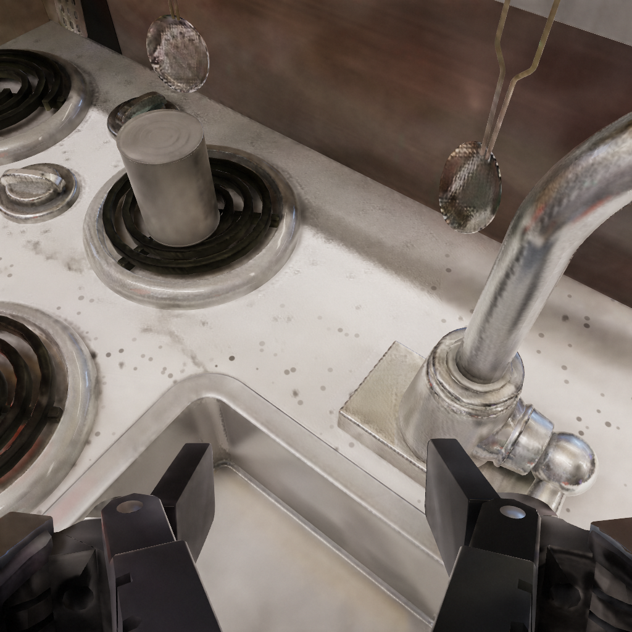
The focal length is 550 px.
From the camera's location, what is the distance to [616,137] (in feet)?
0.402

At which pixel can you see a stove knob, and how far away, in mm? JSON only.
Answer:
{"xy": [26, 191], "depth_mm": 352}

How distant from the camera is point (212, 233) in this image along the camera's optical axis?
1.050 ft

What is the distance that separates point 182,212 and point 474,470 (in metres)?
0.220

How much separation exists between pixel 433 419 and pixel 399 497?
5.7cm

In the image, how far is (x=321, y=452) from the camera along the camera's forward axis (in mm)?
265

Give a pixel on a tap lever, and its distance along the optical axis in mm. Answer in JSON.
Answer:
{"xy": [548, 453], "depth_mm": 214}

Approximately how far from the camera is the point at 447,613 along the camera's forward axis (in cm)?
6.8

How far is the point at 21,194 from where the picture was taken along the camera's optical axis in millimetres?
350

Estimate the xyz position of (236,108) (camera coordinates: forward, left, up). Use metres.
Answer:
(0.418, 0.061, 0.158)

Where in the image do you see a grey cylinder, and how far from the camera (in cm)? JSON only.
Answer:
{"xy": [165, 196], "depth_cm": 28.3}

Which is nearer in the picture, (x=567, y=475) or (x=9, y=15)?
(x=567, y=475)

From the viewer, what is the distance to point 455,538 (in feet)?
0.386

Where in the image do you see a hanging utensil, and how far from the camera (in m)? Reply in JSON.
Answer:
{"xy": [460, 192], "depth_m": 0.261}

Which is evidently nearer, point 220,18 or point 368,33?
point 368,33

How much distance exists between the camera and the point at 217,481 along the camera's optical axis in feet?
1.065

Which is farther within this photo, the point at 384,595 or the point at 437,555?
the point at 384,595

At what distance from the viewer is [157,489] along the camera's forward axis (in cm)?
11.8

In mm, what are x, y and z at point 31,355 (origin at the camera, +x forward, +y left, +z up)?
(289, 149, -21)

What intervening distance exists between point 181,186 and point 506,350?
0.595ft

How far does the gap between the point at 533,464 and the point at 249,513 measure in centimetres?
16.7

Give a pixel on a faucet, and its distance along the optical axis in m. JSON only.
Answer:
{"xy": [579, 199], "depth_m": 0.130}
